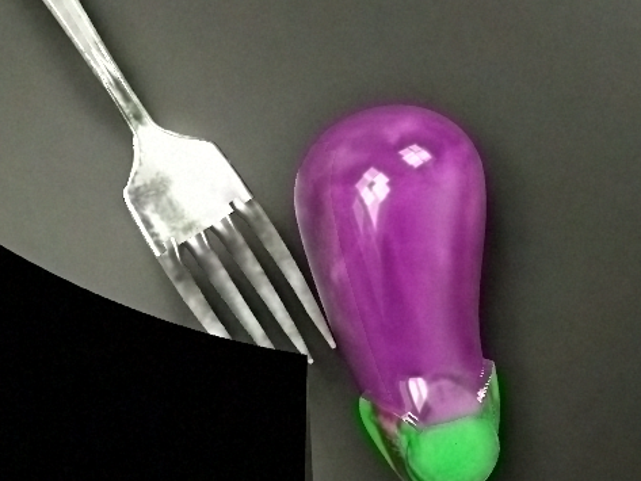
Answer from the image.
Of the silver fork at column 183, row 203 and the purple eggplant toy at column 395, row 232, the more remote from the camera is the silver fork.
The depth of point column 502, row 447 is twenty-seven centimetres.
Comparing how far point column 564, row 11 and point column 451, row 358 are from the camera, the nearer is point column 451, row 358.
The direct distance between the silver fork at column 183, row 203 and the purple eggplant toy at column 395, row 232 works out to six centimetres.
